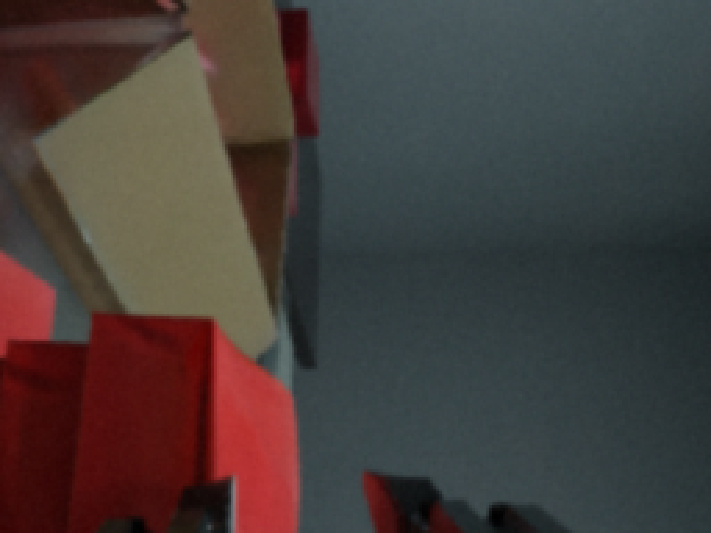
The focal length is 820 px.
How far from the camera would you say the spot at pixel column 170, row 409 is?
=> 26cm
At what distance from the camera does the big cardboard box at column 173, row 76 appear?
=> 55cm
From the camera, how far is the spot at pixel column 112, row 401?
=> 26cm
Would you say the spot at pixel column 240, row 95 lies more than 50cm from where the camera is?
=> Yes
